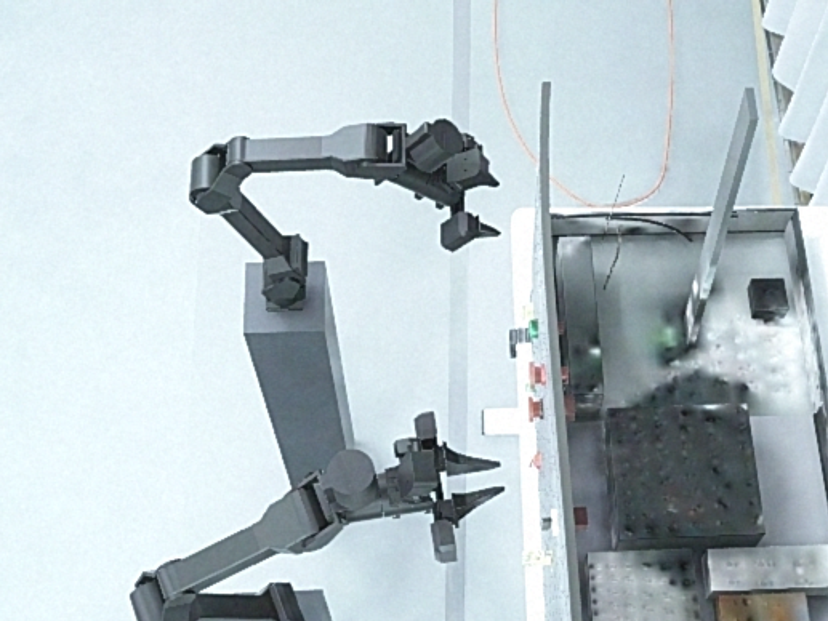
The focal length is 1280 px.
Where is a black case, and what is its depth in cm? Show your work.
Pixel: (659, 487)
Opposite edges: (607, 484), (757, 470)
Size in the image = √((757 - 607)² + (484 - 470)²) = 151 px
True size ≈ 24.1 cm
Depth = focal length × true size / size in the image = 1280 × 24.1 / 151 = 204.3 cm
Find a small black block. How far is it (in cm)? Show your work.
Pixel: (759, 295)
Opposite edges: (766, 278), (769, 318)
Size in the image = √((769 - 766)² + (318 - 278)²) = 40 px
True size ≈ 7.0 cm
Depth = focal length × true size / size in the image = 1280 × 7.0 / 40 = 224.0 cm
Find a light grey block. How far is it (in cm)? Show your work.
Pixel: (790, 573)
Opposite edges: (767, 547), (769, 593)
Size in the image = √((769 - 767)² + (593 - 547)²) = 46 px
True size ≈ 7.4 cm
Depth = focal length × true size / size in the image = 1280 × 7.4 / 46 = 205.9 cm
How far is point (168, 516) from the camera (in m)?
2.944
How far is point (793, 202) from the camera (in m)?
3.385
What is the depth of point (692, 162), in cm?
342.5
